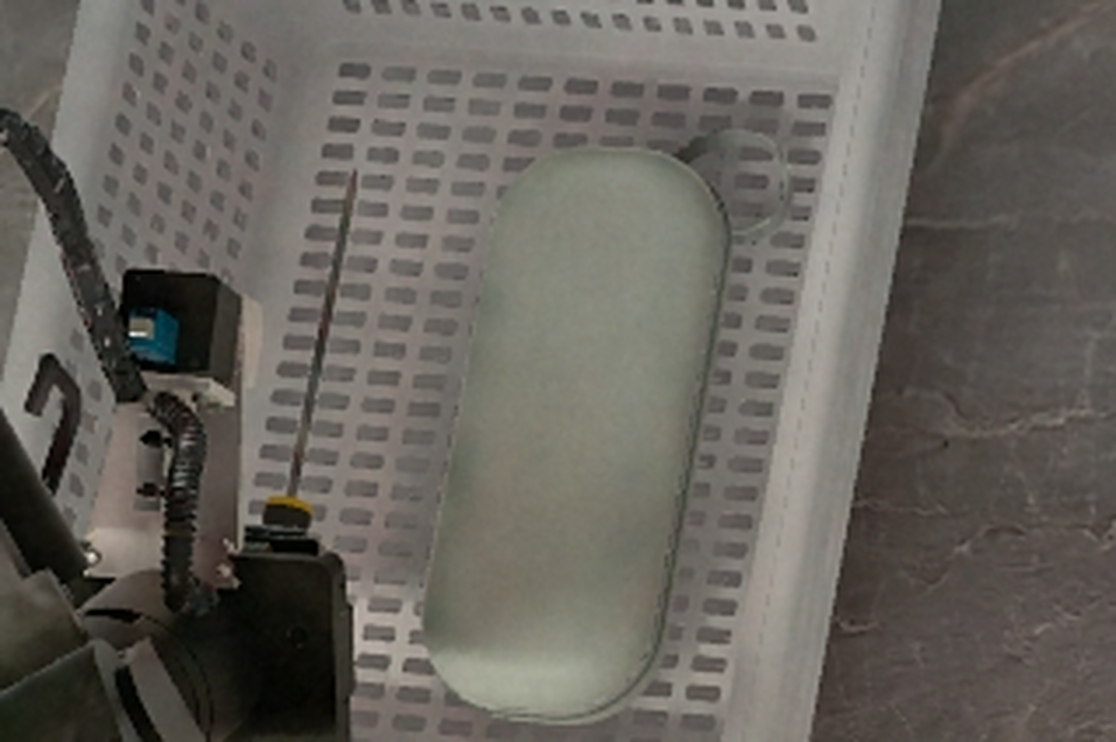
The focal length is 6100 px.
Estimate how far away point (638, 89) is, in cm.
200.4
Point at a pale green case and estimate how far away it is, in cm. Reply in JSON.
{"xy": [537, 530], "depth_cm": 190.6}
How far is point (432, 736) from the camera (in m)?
1.945
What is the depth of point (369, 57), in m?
2.019
